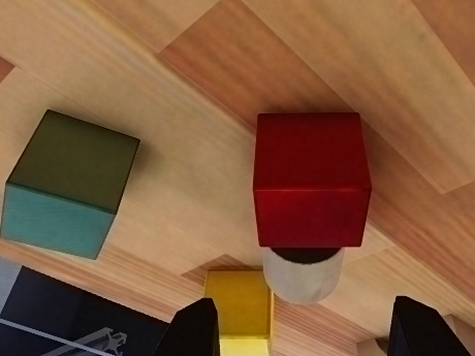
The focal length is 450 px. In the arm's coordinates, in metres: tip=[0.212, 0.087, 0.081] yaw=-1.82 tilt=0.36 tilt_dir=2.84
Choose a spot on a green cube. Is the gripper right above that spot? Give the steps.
Green cube: at (84, 187)
Where the gripper would land: (303, 270)
Gap right in the image ≈ -0.061 m
Gap up in the image ≈ 0.034 m
Image right, in the arm's axes = (cos(yaw), sin(yaw)) = (cos(-1.82), sin(-1.82)) = (-0.247, -0.969)
Image up, in the arm's axes = (-sin(yaw), cos(yaw)) = (0.969, -0.247)
Move = gap right × image right + gap up × image up = -0.061 × (-0.247, -0.969) + 0.034 × (0.969, -0.247) = (0.048, 0.051) m
Goal = tip + move = (0.212, 0.087) + (0.048, 0.051) = (0.260, 0.138) m
Distance to move = √(0.048² + 0.051²) = 0.070 m
Lined up (within 0.02 m)? 0.070 ≥ 0.02, so no
